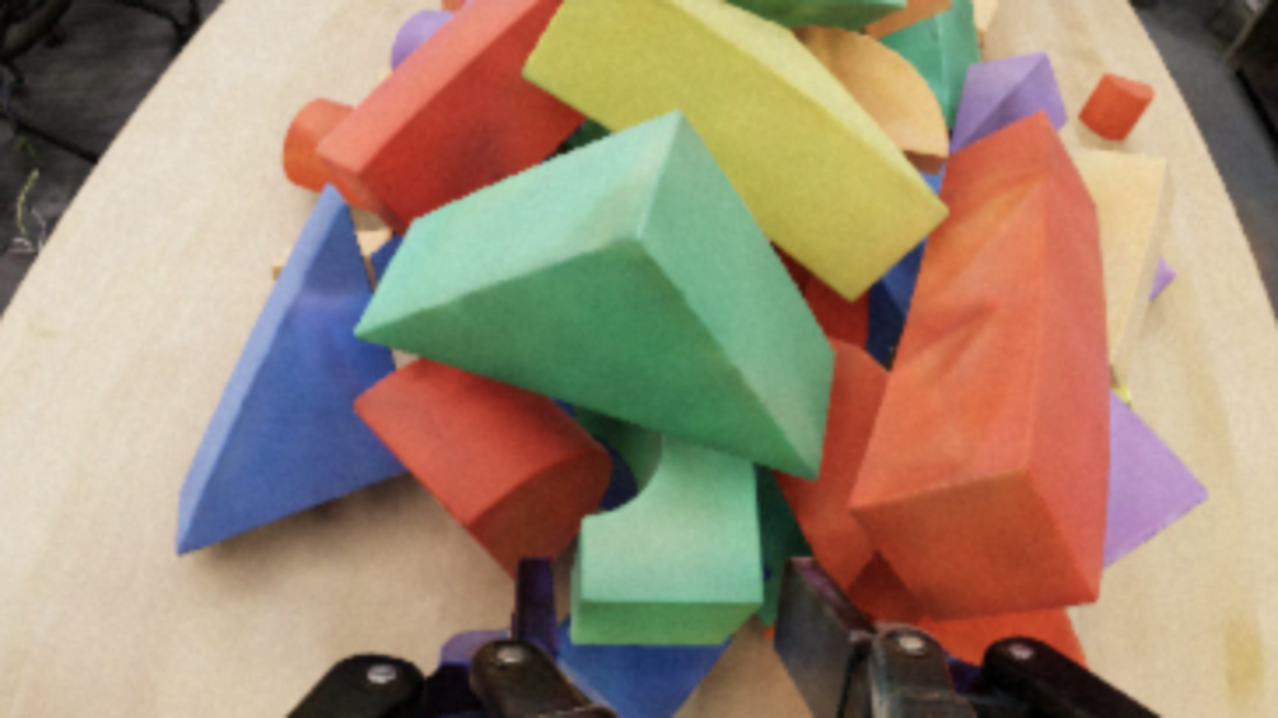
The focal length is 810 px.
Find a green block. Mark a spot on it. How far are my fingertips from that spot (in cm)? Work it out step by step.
Where the fingertips would meet: pixel (666, 594), depth ≈ 16.5 cm
Green block: pixel (621, 593), depth ≈ 15.4 cm
Ahead = object depth − fingertip depth = 15.4 − 16.5 = -1.1 cm
Right of the fingertips ≈ -1.0 cm
Down from the fingertips ≈ -0.2 cm
Straight-line distance = √(ahead² + right² + down²) = √((-1.1)² + (-1.0)² + (-0.2)²) = 1.5 cm
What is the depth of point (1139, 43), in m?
0.41
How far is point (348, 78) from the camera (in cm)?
32.3
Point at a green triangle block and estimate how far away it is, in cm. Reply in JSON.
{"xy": [635, 271], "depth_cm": 12.7}
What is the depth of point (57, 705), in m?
0.20
